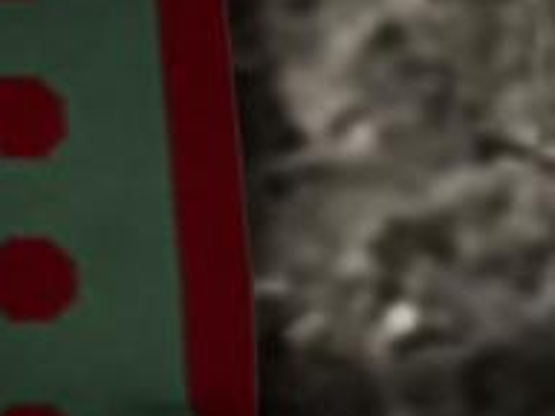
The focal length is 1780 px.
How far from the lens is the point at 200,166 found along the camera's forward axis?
15.7cm

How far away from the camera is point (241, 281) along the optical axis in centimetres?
15.4

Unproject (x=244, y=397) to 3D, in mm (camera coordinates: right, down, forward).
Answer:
(-3, 16, 150)

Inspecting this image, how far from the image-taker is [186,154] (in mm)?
158

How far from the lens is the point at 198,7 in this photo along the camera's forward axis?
16.0 centimetres

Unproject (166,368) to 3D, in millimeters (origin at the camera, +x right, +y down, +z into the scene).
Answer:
(-9, 14, 151)

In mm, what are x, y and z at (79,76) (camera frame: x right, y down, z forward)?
(-18, -12, 160)

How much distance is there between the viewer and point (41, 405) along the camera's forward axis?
0.15 meters

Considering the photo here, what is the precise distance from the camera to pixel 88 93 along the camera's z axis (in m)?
0.16

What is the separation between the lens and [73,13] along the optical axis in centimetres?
16.1

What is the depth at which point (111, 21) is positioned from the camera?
0.16 meters

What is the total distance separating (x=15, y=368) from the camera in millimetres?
153
